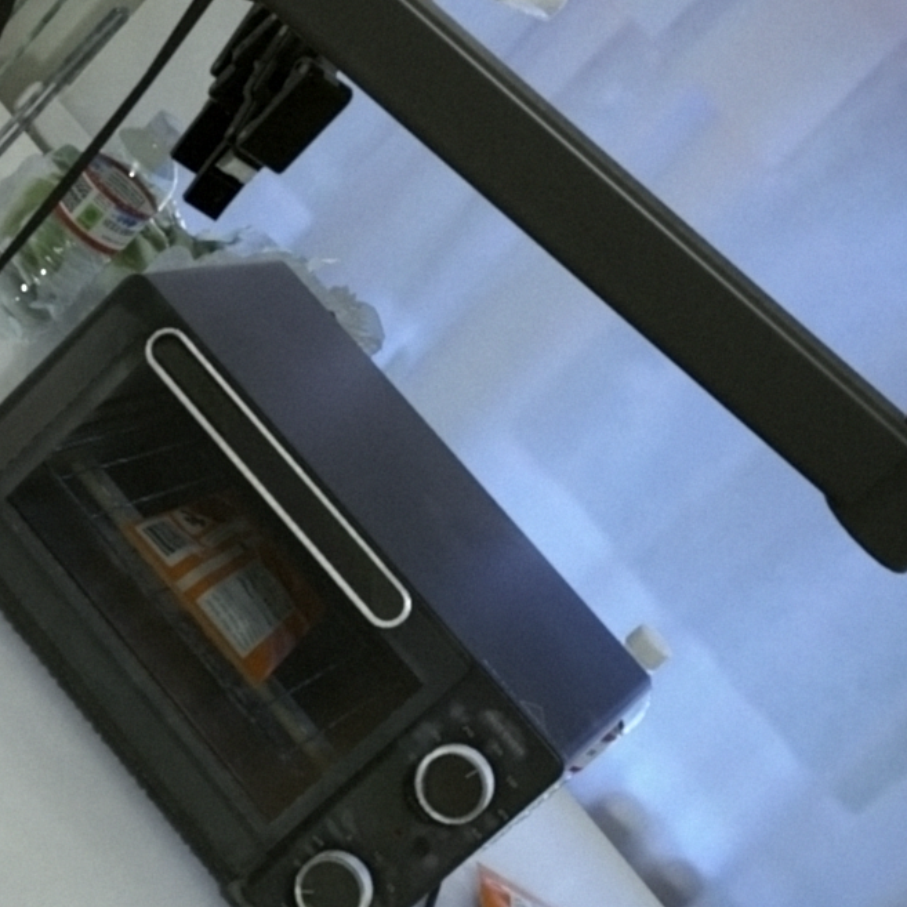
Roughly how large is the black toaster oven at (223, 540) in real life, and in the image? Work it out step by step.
True span ≈ 35.8 cm
Edge pixels: (56, 348), (485, 843)
Apparent span = √((485 - 56)² + (843 - 348)²) = 655 px
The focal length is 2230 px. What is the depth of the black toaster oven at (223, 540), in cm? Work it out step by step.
Depth = focal length × true span / apparent span = 2230 × 35.8 / 655 = 121.9 cm
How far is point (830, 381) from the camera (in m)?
0.520
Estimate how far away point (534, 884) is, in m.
1.516
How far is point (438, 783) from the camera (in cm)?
116.0
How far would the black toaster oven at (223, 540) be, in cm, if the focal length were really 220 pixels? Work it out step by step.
Depth = focal length × true span / apparent span = 220 × 35.8 / 655 = 12.0 cm
